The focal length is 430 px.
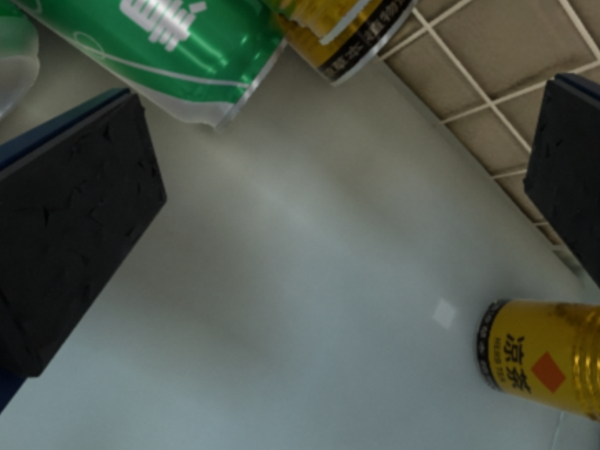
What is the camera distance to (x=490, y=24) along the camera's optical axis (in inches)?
8.60

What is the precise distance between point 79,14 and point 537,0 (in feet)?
0.651

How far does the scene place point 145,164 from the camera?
0.301 feet

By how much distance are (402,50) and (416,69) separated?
16 millimetres

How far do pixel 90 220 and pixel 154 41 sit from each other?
10.3 cm

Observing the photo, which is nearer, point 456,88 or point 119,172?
point 119,172

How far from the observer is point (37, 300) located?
61 mm

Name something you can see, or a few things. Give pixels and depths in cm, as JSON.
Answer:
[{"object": "gold can", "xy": [536, 333], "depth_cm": 23.9}]

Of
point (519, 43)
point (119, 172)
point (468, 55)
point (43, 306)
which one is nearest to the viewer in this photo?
point (43, 306)

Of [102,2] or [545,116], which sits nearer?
[545,116]

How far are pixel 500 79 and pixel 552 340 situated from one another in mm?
155

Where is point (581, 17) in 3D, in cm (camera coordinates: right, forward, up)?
(13.5, 19.0, 9.9)

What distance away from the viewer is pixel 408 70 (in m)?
0.279

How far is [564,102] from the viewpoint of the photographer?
73mm

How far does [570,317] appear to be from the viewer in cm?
23.0

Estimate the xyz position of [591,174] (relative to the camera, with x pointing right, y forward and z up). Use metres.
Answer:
(0.048, 0.065, 0.008)

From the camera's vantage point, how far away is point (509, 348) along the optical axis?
9.89 inches

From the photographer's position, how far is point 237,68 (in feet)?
0.527
